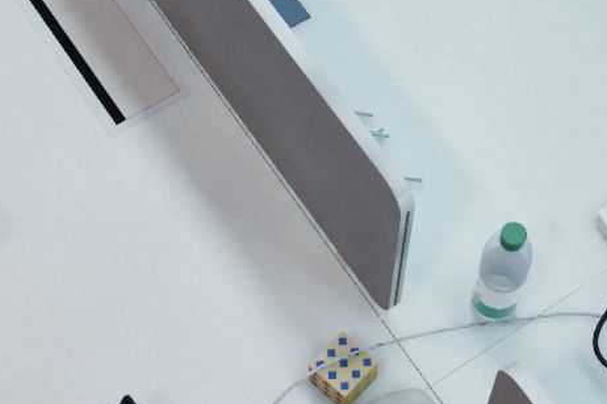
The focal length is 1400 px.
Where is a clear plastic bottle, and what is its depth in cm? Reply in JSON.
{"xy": [498, 265], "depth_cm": 156.5}
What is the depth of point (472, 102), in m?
1.862
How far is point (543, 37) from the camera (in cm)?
191.7
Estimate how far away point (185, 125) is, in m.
1.807
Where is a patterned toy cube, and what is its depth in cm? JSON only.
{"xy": [333, 381], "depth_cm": 161.9}
